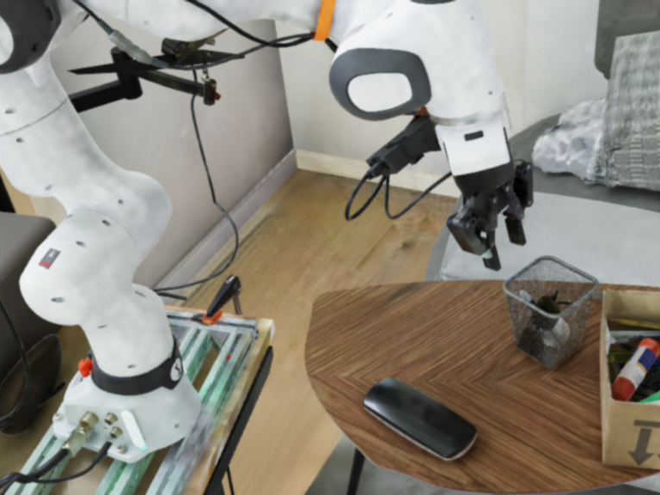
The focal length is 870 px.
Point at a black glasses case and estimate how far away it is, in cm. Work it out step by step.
Pixel: (443, 443)
Endpoints: (406, 439), (432, 398)
Size in pixels = √((432 − 406)² + (439 − 398)²) = 49 px
Actual size ≈ 6.5 cm
Distance = focal length × actual size ÷ size in pixels = 870 × 6.5 ÷ 49 = 115.4 cm
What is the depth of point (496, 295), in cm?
130.7
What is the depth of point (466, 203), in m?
1.011
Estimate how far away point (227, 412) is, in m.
1.422
